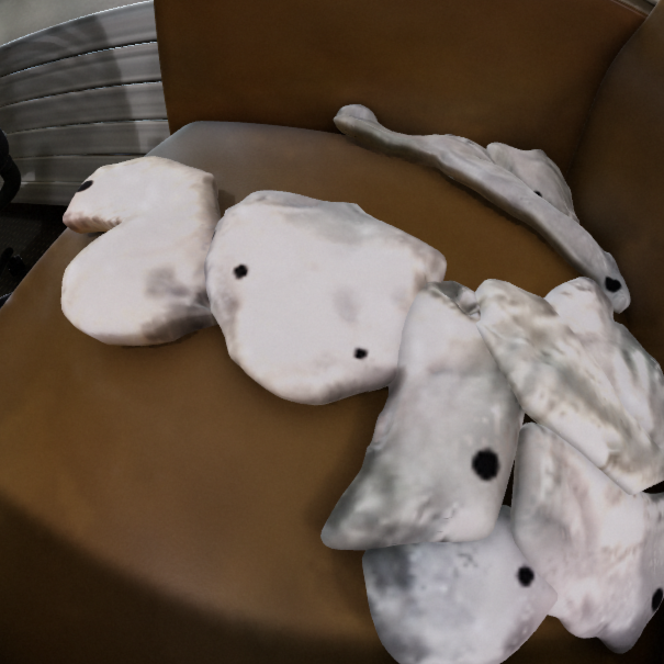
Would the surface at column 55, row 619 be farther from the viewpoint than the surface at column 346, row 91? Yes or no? No.
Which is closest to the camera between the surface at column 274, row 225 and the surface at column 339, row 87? The surface at column 274, row 225.
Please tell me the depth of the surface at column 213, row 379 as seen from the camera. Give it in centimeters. About 17.3 centimeters.
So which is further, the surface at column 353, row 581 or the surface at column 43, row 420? The surface at column 43, row 420.
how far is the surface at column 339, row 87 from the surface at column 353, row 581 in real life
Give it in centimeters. About 41.9 centimeters.
